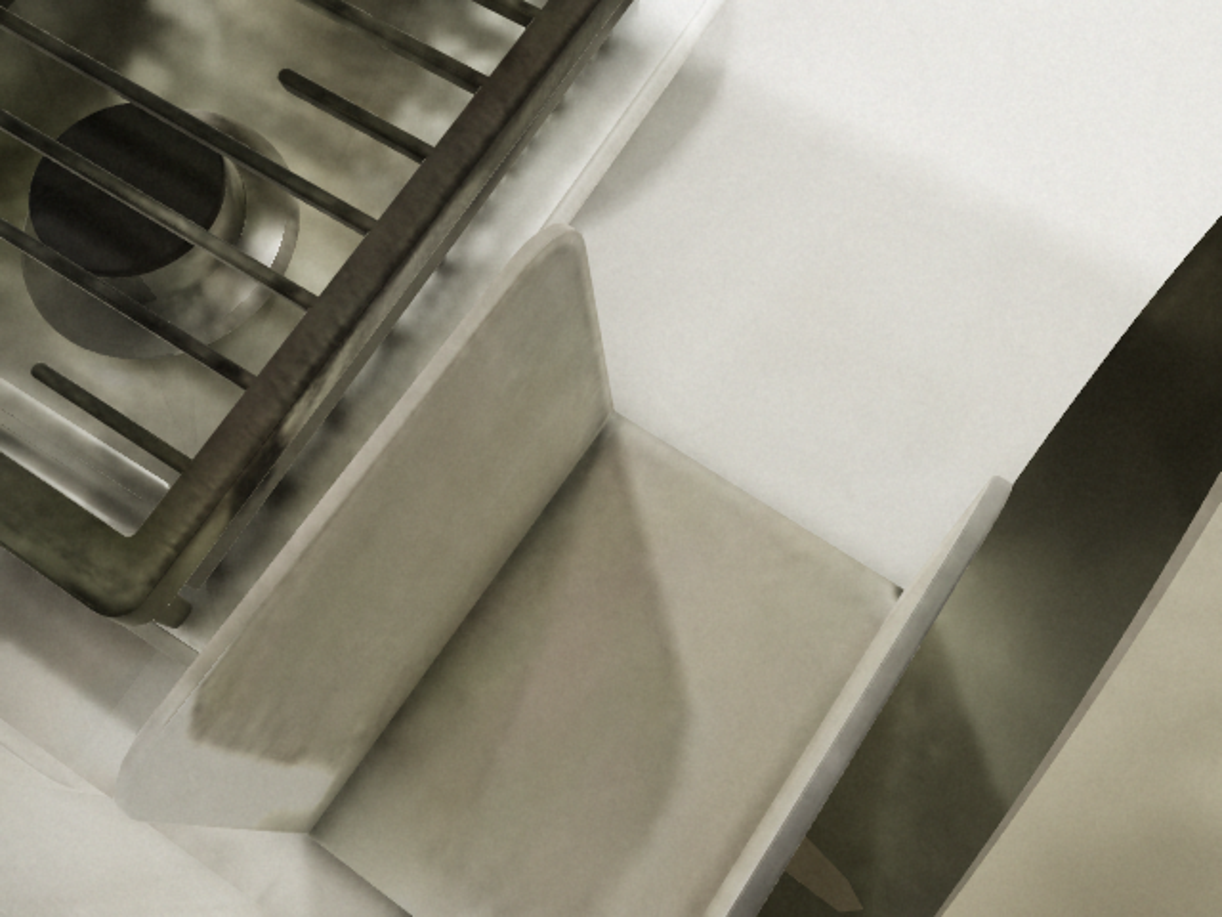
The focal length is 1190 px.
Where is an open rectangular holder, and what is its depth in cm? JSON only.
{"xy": [512, 715], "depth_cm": 39.7}
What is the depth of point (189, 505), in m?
0.38
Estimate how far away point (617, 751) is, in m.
0.39
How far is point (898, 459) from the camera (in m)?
0.42
